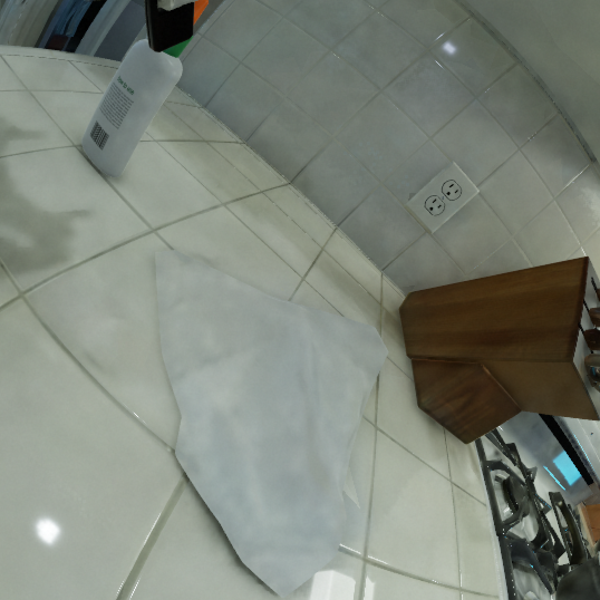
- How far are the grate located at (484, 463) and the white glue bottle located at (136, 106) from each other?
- ~53.6 cm
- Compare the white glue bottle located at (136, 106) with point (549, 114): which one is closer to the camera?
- The white glue bottle located at (136, 106) is closest.
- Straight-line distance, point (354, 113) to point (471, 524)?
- It comes to 56.6 cm.
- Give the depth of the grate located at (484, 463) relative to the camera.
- 34.6 cm, roughly.
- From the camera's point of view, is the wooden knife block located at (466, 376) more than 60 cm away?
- no
